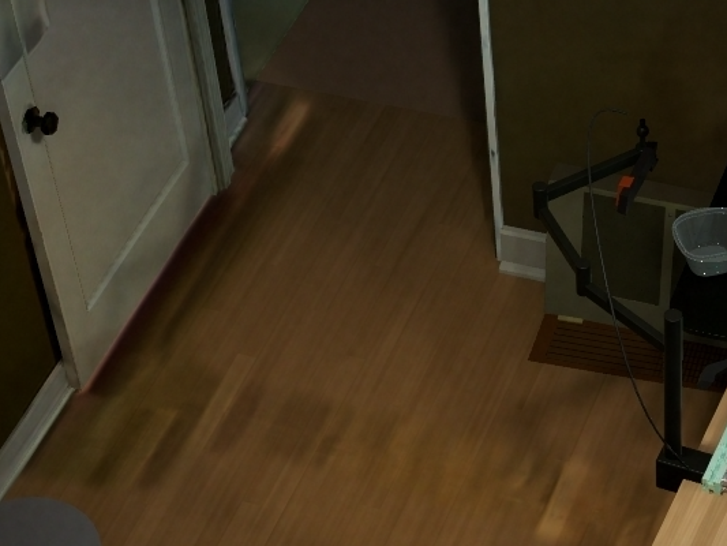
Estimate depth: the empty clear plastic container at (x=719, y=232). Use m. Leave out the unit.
5.15
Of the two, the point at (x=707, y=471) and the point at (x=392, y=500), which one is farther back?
point at (x=392, y=500)
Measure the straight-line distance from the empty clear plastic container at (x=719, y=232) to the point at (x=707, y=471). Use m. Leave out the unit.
0.78
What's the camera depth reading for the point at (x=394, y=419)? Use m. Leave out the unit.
5.86
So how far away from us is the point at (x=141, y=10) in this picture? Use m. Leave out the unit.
5.92
